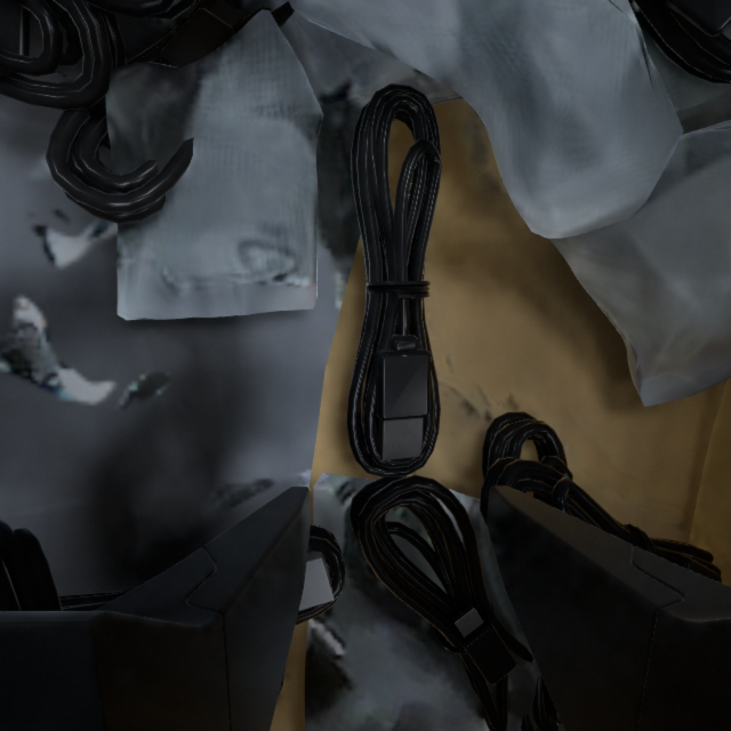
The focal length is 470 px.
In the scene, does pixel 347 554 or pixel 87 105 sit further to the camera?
pixel 347 554

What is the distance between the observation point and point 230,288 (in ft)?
0.380

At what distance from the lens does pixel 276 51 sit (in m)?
0.109

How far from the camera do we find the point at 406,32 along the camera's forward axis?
0.308ft

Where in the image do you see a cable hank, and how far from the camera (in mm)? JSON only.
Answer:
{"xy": [451, 564], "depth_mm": 120}

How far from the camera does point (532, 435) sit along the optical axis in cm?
13.6

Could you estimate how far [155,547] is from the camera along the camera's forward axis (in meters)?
0.129

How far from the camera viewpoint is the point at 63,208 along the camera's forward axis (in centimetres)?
12.0

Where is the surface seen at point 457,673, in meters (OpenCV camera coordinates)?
(0.025, 0.085, 0.128)

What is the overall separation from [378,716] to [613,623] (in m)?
0.099

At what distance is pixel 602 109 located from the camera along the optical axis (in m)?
0.097

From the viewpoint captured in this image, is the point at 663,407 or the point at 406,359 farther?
the point at 663,407

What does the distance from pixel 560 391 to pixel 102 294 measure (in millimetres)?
136

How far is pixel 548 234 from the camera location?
110mm

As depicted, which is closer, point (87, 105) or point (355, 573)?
point (87, 105)

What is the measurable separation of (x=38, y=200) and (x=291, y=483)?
0.101 meters

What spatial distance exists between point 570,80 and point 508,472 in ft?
0.289

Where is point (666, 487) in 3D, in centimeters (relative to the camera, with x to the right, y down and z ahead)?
(10.1, 4.1, 15.6)
